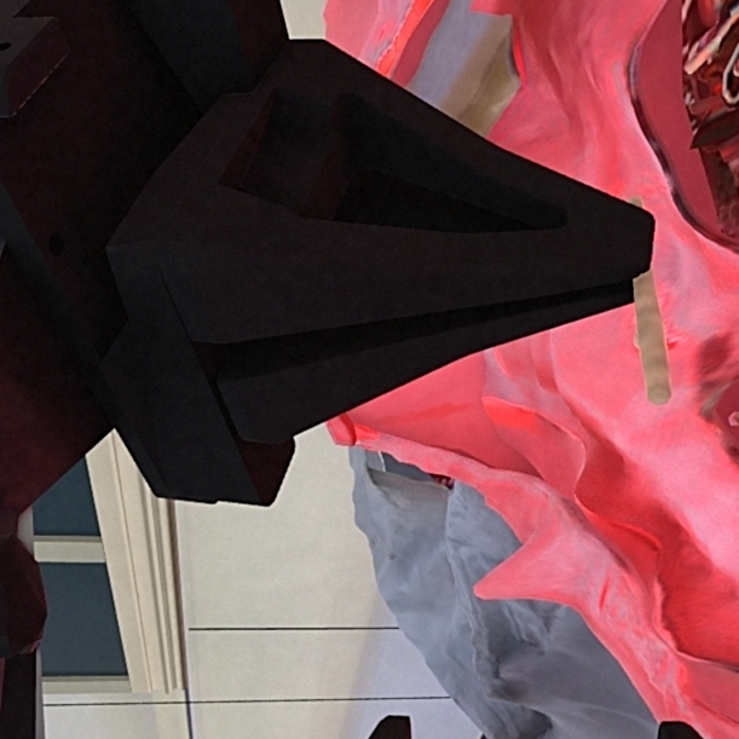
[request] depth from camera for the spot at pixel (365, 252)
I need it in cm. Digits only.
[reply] 15.4
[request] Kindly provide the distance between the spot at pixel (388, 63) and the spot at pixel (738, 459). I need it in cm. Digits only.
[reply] 17.6
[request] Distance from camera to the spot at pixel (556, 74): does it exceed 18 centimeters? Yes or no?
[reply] yes
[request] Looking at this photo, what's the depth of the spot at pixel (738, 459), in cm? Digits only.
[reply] 31.9
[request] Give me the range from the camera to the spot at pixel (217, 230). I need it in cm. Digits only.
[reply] 15.1
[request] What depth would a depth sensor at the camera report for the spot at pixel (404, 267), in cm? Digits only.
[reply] 15.4
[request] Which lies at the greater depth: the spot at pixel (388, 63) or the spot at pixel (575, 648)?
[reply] spot at pixel (575, 648)
